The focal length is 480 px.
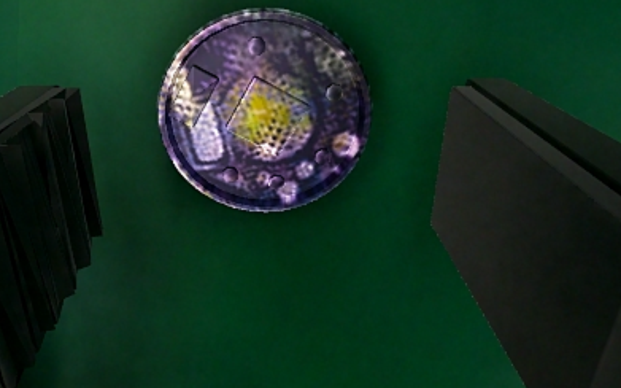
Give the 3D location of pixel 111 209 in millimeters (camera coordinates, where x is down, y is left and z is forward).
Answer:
(3, 48, 112)

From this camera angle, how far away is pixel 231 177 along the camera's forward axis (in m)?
0.10

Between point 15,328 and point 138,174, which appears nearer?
point 15,328

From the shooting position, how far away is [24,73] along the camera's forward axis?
9.5 centimetres

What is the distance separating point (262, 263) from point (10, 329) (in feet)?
0.24

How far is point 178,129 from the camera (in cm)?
9.8

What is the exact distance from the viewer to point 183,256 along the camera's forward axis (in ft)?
0.40

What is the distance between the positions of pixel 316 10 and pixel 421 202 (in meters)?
0.05

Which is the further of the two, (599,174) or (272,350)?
(272,350)

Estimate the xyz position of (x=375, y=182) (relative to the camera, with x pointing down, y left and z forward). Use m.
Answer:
(-0.003, -0.015, 0.115)

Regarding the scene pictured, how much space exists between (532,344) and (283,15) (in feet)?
0.21

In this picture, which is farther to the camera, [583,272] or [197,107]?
[197,107]

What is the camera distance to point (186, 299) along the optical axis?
0.419 ft

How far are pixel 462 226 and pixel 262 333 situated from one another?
7.7 cm

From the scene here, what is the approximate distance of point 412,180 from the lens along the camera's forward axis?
0.381ft

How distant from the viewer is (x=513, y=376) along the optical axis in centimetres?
15.3

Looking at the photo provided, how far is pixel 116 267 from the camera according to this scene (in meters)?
0.12

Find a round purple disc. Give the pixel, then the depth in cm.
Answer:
[280,135], 9.9 cm
